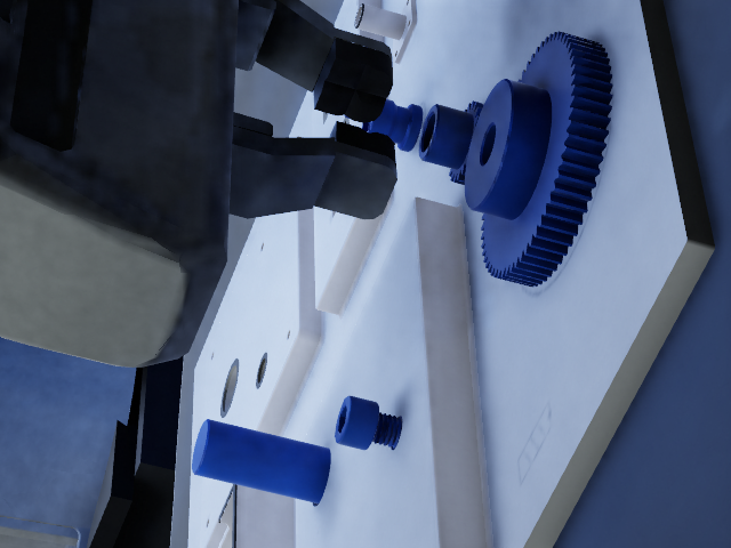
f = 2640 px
Is the blue cylinder at <267, 454> nearer the camera than the large blue gear at <551, 176> is? Reply YES or NO. NO
I need the depth offset of the small blue bolt at <355, 422> relative to point <658, 299>, please. 11.6 centimeters
Point <47, 370> — depth? 123.6 centimeters
Nearer to camera: point <648, 305>, or point <300, 121>? point <648, 305>
Check: point <238, 462> nearer than 40 centimeters to camera? Reply YES or NO. NO
